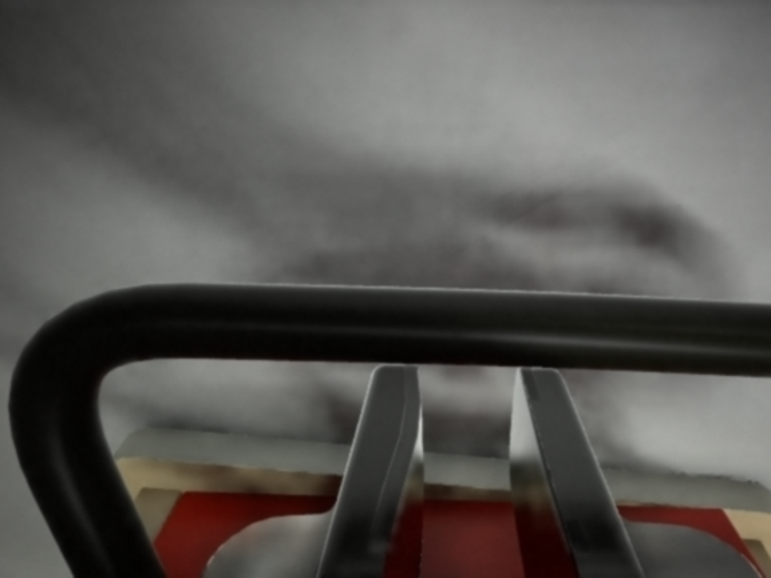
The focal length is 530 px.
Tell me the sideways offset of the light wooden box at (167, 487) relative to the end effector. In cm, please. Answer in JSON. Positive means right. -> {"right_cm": -6.2}
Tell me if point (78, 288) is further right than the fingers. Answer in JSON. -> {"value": false}
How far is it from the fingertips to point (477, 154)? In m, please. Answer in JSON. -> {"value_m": 0.042}
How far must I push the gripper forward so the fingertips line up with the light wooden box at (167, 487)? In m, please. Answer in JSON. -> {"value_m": 0.016}
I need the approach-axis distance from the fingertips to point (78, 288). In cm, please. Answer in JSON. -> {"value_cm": 2.2}
